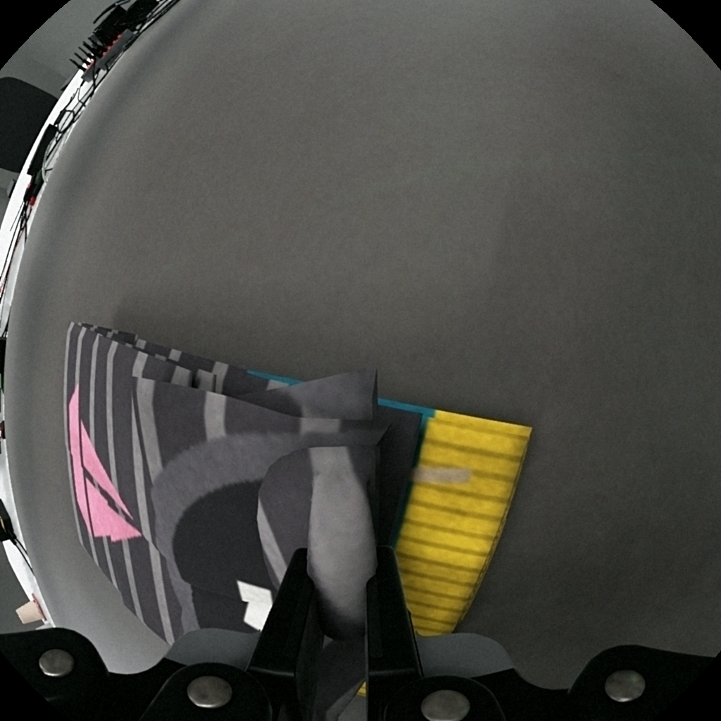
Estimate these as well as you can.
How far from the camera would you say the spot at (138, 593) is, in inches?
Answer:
4.1 inches
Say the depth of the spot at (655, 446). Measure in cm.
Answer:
8.4 centimeters
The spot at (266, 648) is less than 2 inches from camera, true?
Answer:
Yep
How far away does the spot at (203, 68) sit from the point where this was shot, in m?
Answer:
0.160 meters
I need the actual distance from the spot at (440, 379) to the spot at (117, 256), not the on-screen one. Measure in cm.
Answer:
21.8 centimeters
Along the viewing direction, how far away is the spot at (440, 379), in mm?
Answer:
109 millimeters
